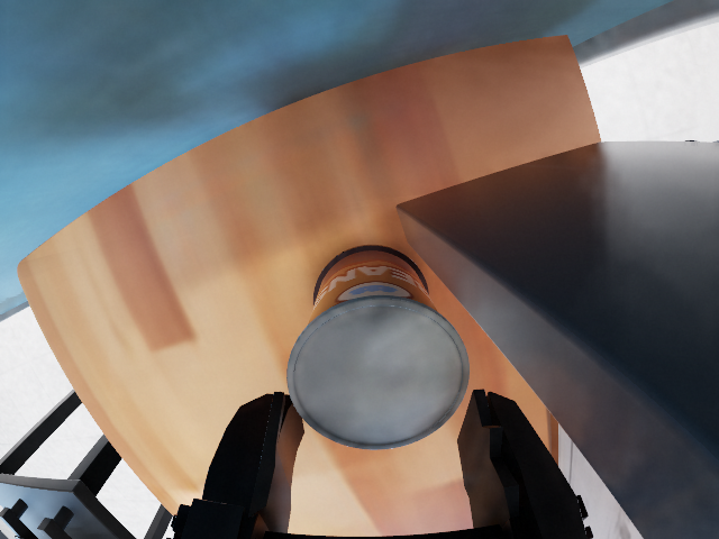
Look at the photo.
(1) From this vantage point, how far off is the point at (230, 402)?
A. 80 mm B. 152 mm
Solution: B
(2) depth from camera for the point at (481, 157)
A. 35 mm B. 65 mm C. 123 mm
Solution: C
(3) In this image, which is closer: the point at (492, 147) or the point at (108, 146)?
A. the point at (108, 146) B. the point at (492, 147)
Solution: A
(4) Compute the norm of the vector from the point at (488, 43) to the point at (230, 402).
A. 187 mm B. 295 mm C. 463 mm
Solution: A
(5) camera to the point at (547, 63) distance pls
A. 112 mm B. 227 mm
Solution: A
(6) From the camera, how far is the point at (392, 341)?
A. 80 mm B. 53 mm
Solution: A
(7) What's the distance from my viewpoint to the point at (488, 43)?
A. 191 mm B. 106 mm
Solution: B
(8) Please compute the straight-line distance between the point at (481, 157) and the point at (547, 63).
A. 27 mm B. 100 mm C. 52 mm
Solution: C
